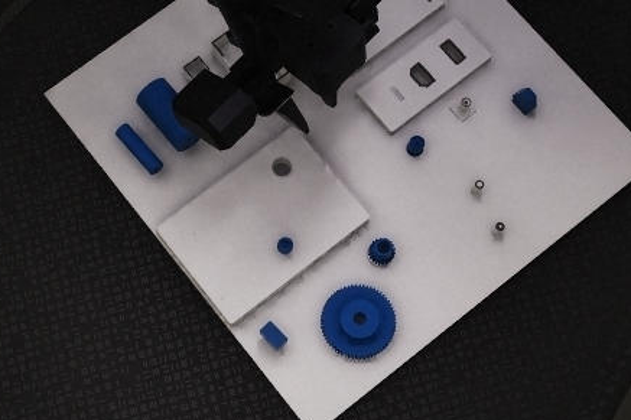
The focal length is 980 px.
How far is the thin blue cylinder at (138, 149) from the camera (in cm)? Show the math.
Real size ≈ 5.2 cm
Edge pixels: (119, 127), (158, 171)
Size in pixels = √((158 − 119)² + (171 − 127)²) = 59 px
Distance = focal length × real size ÷ size in pixels = 980 × 5.2 ÷ 59 = 86.4 cm
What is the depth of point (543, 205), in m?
0.844
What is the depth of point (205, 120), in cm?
69.8
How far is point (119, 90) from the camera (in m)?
0.878
